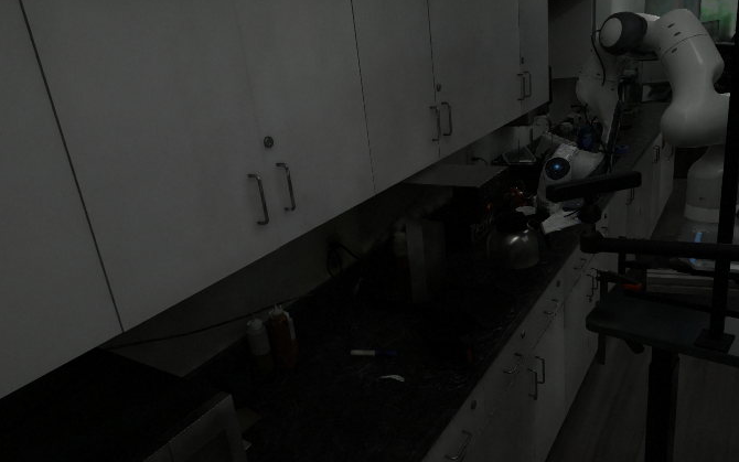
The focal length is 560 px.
**Question:** closer to camera: pixel (549, 386) or the silver coffee pot near (516, 242)? Tell me briefly.
**Answer:** The silver coffee pot near (516, 242) is closer to the camera.

**Question:** How far is the squeeze bottle near (261, 337) from me, looking through this camera? Tell me briefly.
**Answer:** About 1.54 m from the camera.

**Question:** Can you tell how far the base door near (577, 322) is from the camera? Tell me briefly.
**Answer:** Estimated at 2.43 m.

**Question:** Let me know the depth of the cupboard door near (391, 118). Tell me briefly.
**Answer:** Somewhere near 1.57 m.

**Question:** How far away does the cabinet door near (296, 11) sit from the point where this was shot? Tell me briefly.
**Answer:** Approximately 1.21 m.

**Question:** Pixel (249, 233) further away than pixel (461, 63)? (yes/no)
**Answer:** No

**Question:** What's the distance to pixel (60, 434) from the camera position? Tell me briefly.
**Answer:** 0.85 m from the camera.

**Question:** So which is further, pixel (317, 235) or pixel (323, 7)? Tell me briefly.
**Answer:** Pixel (317, 235) is further away.

